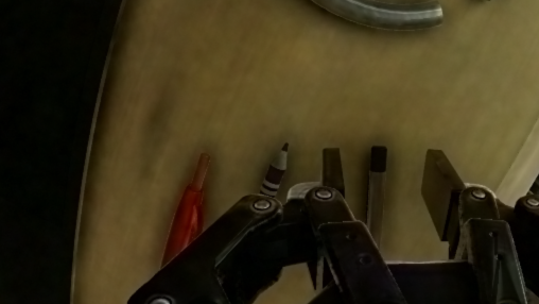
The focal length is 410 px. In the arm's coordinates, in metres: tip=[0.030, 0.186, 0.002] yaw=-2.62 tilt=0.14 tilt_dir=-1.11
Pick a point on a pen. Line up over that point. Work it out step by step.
Pen: pixel (371, 213)
Going straight down, the gripper lands at: (378, 158)
Offset right in the image ≈ -0.001 m
Offset up in the image ≈ -0.028 m
Image right, in the arm's axes = (cos(yaw), sin(yaw)) = (cos(-2.62), sin(-2.62)) = (-0.867, -0.498)
Image up, in the arm's axes = (-sin(yaw), cos(yaw)) = (0.498, -0.867)
Move = offset right × image right + offset up × image up = -0.001 × (-0.867, -0.498) + (-0.028) × (0.498, -0.867) = (-0.013, 0.025) m
New position = tip + move = (0.030, 0.186) + (-0.013, 0.025) = (0.017, 0.211) m
Length of the move = √((-0.013)² + 0.025²) = 0.028 m
Lined up before the move (within 0.02 m)? 0.028 ≥ 0.02, so no
